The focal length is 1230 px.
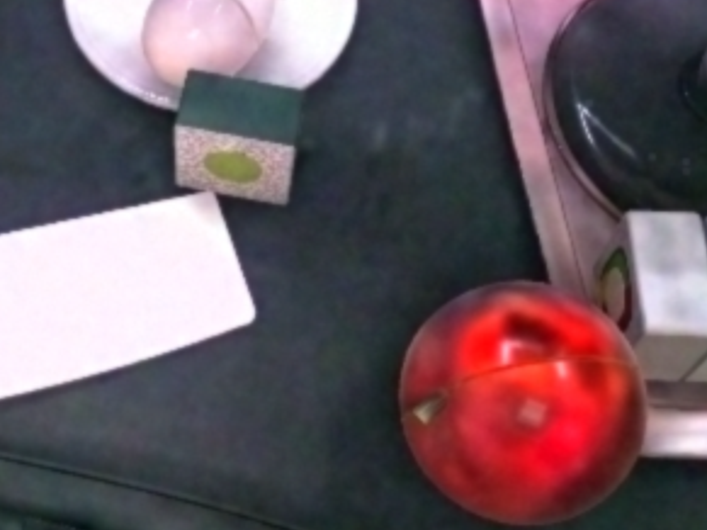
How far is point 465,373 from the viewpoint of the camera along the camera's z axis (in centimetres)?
31.8

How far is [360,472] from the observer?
1.178 ft

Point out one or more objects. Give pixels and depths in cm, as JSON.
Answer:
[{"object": "red toy apple", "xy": [508, 317], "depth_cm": 32.0}, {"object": "knife", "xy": [1, 348], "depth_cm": 35.5}, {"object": "red round fruit", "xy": [533, 450], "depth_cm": 31.1}]

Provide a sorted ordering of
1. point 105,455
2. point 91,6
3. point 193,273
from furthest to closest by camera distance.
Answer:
1. point 91,6
2. point 193,273
3. point 105,455

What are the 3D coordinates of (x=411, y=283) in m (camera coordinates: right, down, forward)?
(0.018, 0.005, 0.387)

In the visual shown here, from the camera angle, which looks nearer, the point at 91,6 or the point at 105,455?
the point at 105,455

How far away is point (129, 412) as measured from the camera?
1.172 ft

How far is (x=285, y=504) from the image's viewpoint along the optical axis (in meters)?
0.352

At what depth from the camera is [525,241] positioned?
39.8cm

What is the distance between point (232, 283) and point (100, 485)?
0.236 feet

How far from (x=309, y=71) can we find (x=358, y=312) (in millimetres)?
82

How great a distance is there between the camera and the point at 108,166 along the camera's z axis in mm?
390

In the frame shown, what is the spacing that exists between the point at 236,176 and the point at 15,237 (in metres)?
0.071

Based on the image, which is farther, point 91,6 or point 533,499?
point 91,6

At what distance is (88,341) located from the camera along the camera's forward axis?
0.361 metres

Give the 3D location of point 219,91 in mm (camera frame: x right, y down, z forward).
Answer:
(-40, -52, 364)

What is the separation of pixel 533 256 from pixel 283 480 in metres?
0.107

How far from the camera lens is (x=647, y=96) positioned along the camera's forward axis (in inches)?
16.12
